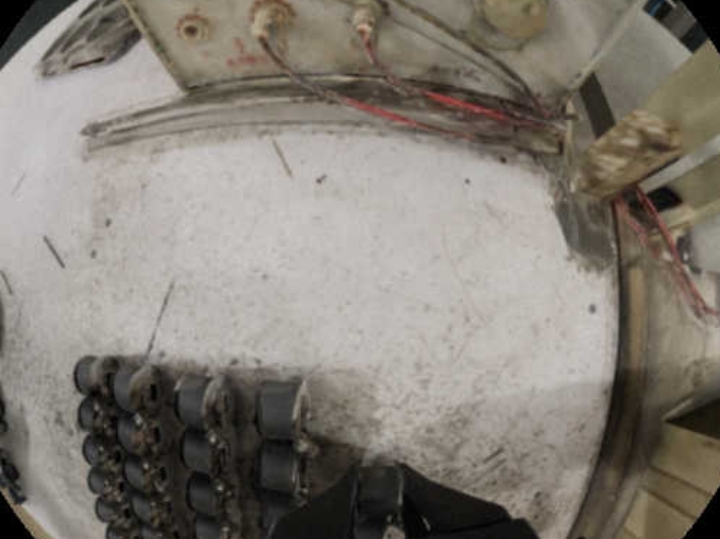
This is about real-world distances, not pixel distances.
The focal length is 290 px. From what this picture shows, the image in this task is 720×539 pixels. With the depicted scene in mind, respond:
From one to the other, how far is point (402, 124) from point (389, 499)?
21.4cm

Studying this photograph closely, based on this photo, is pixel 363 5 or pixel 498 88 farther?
pixel 498 88

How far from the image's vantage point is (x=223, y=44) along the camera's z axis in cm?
12.6

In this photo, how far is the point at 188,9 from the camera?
94 mm

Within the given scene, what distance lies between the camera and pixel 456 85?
15.4 centimetres

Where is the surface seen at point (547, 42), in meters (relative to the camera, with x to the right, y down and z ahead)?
(0.103, -0.124, 0.100)

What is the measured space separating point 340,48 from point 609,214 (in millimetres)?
221

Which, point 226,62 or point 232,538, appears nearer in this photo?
point 232,538

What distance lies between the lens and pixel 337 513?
6.3 cm

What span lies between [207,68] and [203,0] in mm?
58

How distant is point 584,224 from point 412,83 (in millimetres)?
153

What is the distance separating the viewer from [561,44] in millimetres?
97

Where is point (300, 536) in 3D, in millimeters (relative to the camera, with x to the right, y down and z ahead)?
(-15, 67, 49)

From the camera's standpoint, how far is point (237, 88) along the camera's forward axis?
15.8cm

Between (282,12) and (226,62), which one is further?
(226,62)

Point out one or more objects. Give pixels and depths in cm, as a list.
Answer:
- metal rail (149, 119): 16.7 cm

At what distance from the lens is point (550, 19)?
8.5 centimetres

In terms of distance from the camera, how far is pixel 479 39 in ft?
0.374
